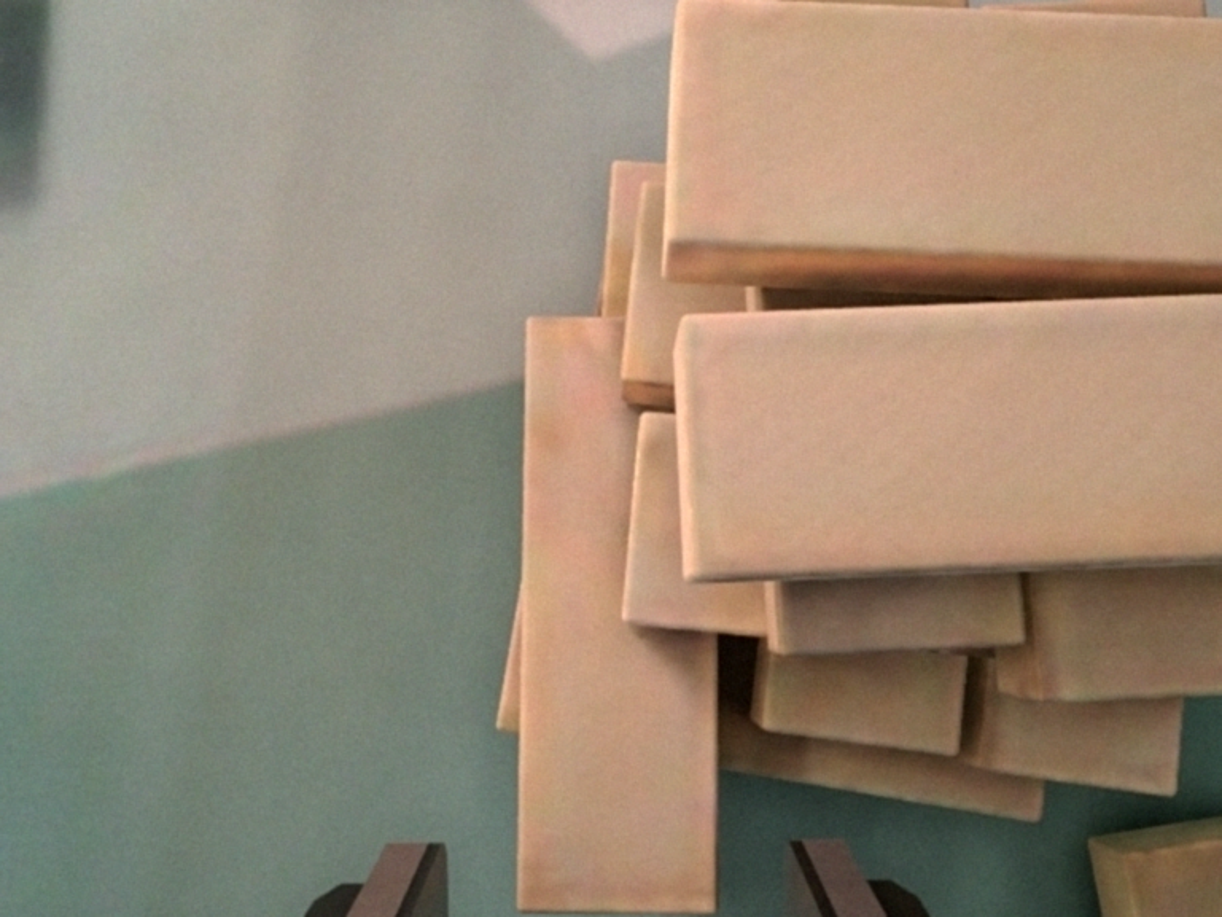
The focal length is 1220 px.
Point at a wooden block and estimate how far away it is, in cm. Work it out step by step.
Pixel: (807, 401)
Opposite edges: (946, 304), (956, 574)
Size in pixels = sqrt((956 - 946)**2 + (574 - 304)**2) = 270 px
Actual size ~ 2.5 cm
Depth = focal length * actual size / size in pixels = 1220 * 2.5 / 270 = 11.3 cm
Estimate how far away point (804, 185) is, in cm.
11.5
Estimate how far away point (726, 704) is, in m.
0.167
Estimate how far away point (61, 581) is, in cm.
20.1
